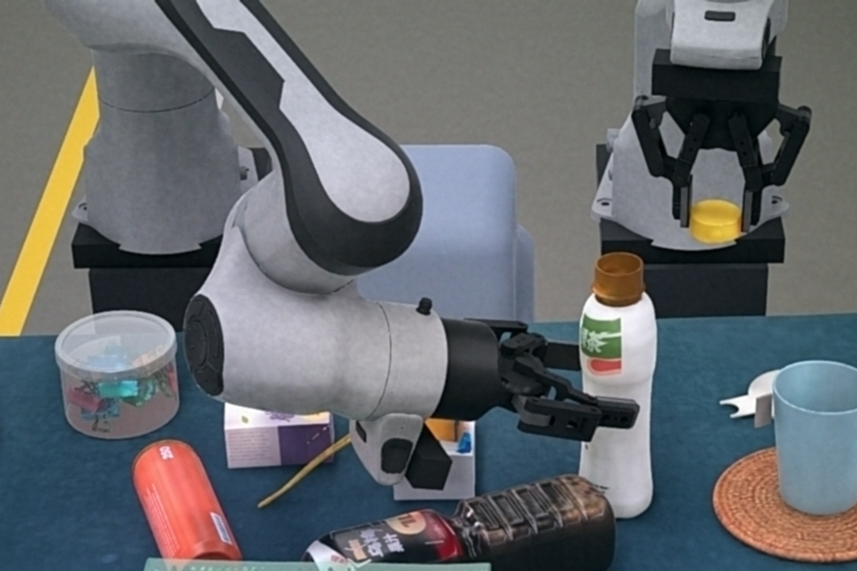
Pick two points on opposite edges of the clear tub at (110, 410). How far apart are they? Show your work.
Actual size ~ 9.6 cm
Edges: (64, 406), (178, 393)
Size in pixels = sqrt((178 - 64)**2 + (406 - 393)**2) = 115 px
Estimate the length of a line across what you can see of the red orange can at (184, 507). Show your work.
Actual size ~ 5.4 cm
Edges: (149, 522), (214, 495)
Size in pixels = sqrt((214 - 149)**2 + (522 - 495)**2) = 70 px
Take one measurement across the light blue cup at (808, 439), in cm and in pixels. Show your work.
Actual size ~ 11.7 cm
Edges: (797, 509), (822, 361)
Size in pixels = sqrt((822 - 797)**2 + (509 - 361)**2) = 150 px
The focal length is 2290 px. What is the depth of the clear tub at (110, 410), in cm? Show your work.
Depth = focal length * actual size / size in pixels = 2290 * 9.6 / 115 = 191.2 cm
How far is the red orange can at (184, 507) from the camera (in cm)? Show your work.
Depth = focal length * actual size / size in pixels = 2290 * 5.4 / 70 = 176.7 cm
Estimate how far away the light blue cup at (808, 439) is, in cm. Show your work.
Depth = focal length * actual size / size in pixels = 2290 * 11.7 / 150 = 178.6 cm
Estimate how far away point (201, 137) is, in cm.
213.0
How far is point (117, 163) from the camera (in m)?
2.136
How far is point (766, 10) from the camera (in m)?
1.618
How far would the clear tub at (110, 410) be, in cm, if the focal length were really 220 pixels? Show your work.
Depth = focal length * actual size / size in pixels = 220 * 9.6 / 115 = 18.4 cm
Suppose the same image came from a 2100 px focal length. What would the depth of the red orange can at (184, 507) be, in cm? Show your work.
Depth = focal length * actual size / size in pixels = 2100 * 5.4 / 70 = 162.0 cm
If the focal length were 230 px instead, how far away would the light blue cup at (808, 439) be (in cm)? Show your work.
Depth = focal length * actual size / size in pixels = 230 * 11.7 / 150 = 17.9 cm
